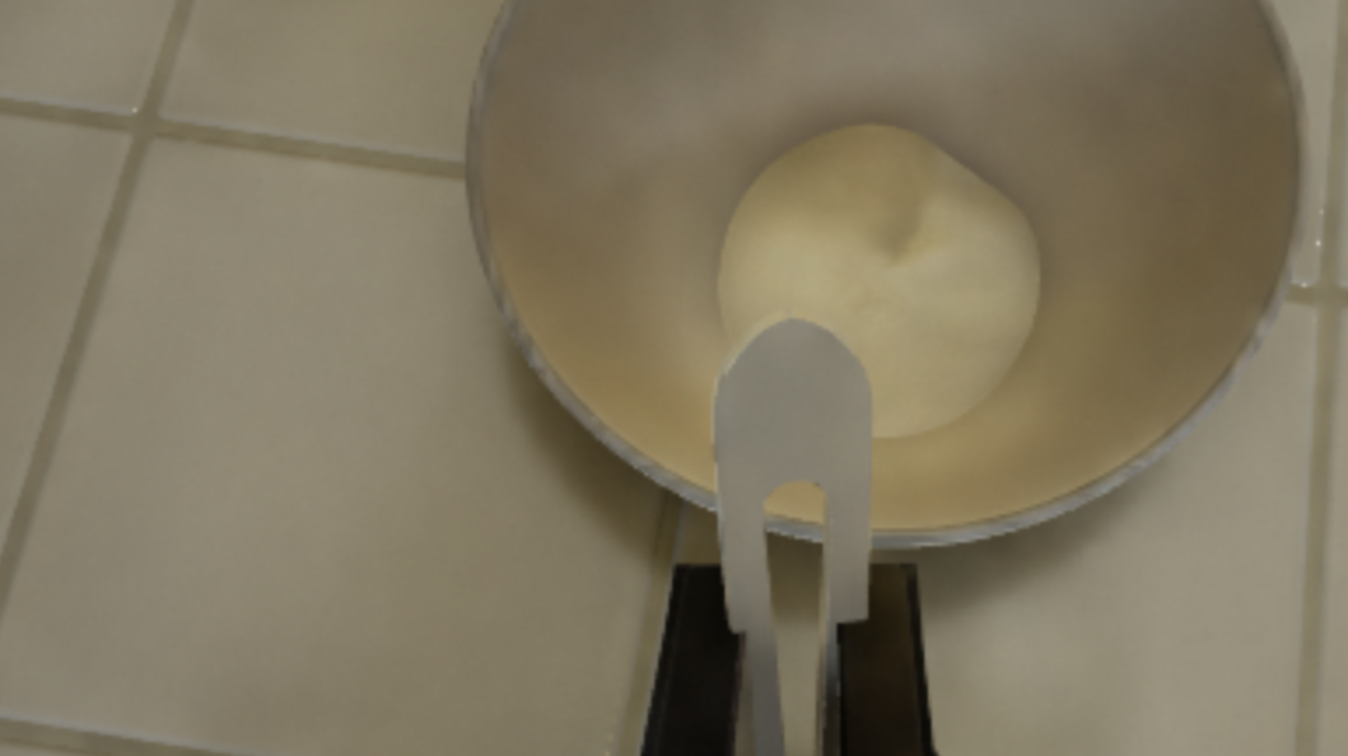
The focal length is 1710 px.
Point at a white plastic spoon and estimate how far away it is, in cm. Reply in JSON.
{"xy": [779, 407], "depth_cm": 13.5}
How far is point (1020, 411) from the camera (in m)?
0.289
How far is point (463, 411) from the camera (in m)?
0.304
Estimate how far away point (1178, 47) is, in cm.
28.3
